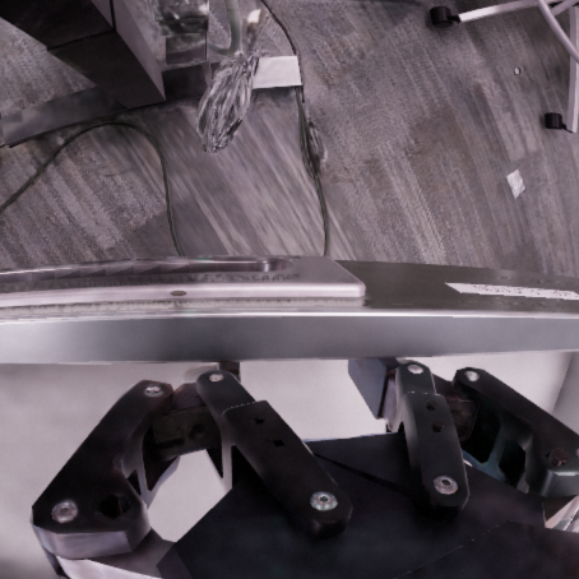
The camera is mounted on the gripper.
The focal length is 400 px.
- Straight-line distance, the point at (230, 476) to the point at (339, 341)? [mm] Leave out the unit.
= 57
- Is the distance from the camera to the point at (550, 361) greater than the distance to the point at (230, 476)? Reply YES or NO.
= YES.
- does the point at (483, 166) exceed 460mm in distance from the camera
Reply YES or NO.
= YES.
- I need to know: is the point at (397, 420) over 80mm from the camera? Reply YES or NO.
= YES.
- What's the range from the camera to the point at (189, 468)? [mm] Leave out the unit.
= 219
